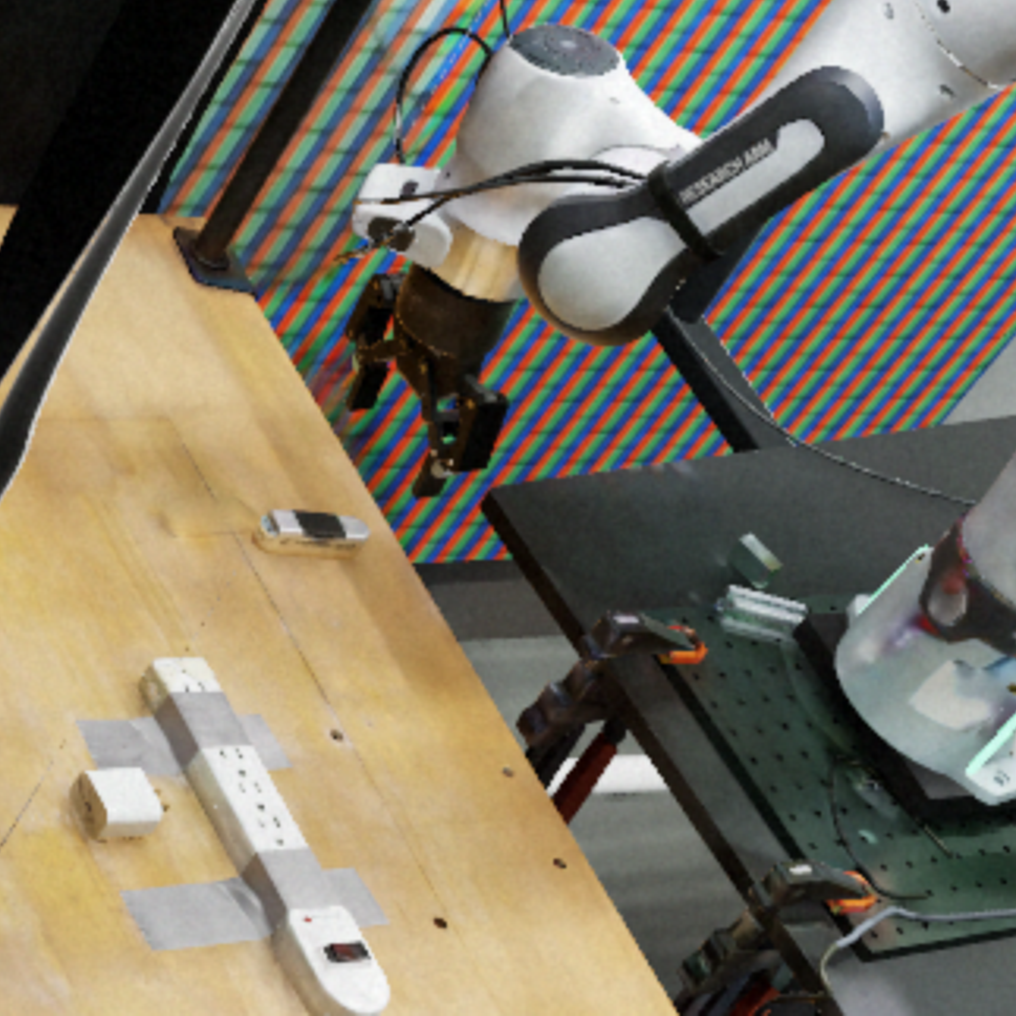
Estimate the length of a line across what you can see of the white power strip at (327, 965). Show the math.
True size ≈ 5.4 cm
Edges: (292, 986), (367, 943)
Apparent size = √((367 − 292)² + (986 − 943)²) = 86 px
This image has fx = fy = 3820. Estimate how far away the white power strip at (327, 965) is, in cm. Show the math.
Depth = focal length × true size / apparent size = 3820 × 5.4 / 86 = 239.9 cm
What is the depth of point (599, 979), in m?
2.501
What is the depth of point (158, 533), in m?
2.625
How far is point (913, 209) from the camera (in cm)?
369.8
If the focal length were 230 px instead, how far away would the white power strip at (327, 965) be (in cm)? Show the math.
Depth = focal length × true size / apparent size = 230 × 5.4 / 86 = 14.4 cm
